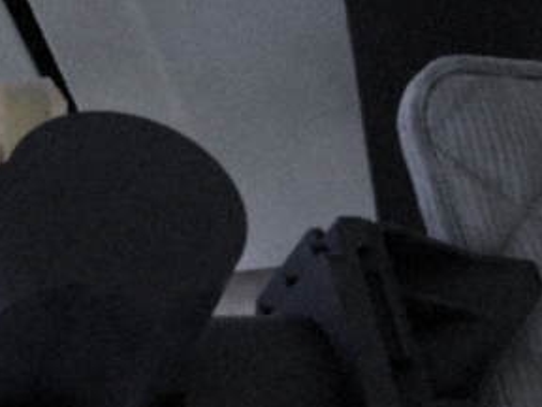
What's the range from the camera to pixel (x=179, y=362)?
29.5 cm
Which has the lower depth value, pixel (x=375, y=279) or pixel (x=91, y=302)?
Pixel (x=91, y=302)
i need the depth for pixel (x=414, y=200)
59.3 cm
what is distance of pixel (x=121, y=166) to the camera
28.5 cm
In terms of distance to the camera, which is greater: pixel (x=160, y=210) or pixel (x=317, y=383)?
Pixel (x=317, y=383)
